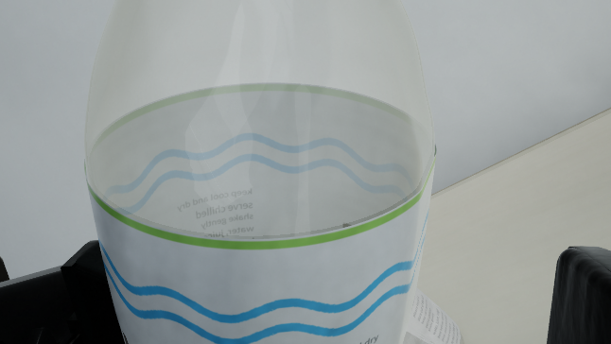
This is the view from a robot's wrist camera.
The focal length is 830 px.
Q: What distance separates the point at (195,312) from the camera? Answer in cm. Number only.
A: 14.5
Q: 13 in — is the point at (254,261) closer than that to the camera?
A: Yes.
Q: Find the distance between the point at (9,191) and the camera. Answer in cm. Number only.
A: 85.8
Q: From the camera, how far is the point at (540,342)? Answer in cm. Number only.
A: 43.1
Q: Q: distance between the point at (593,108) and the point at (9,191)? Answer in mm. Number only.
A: 591
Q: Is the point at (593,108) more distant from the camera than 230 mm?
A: Yes.
